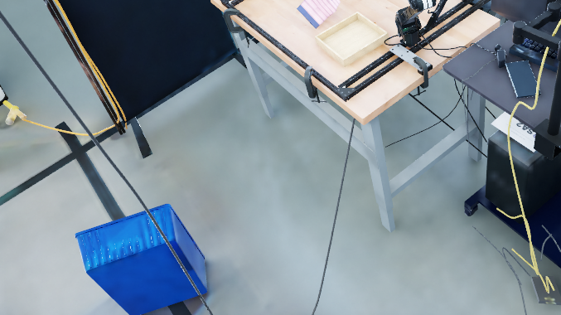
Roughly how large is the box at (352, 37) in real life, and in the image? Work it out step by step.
True span ≈ 24.5 cm
Edges: (328, 52), (376, 23)
Span in the image = sqrt((376 - 328)^2 + (52 - 23)^2) = 56 px
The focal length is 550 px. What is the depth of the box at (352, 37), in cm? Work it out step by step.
Depth = focal length * true span / span in the image = 550 * 24.5 / 56 = 240.6 cm
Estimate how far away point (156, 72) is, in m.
3.505
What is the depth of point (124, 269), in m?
2.344
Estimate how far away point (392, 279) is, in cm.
259.4
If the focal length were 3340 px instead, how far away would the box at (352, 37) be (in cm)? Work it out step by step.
Depth = focal length * true span / span in the image = 3340 * 24.5 / 56 = 1461.2 cm
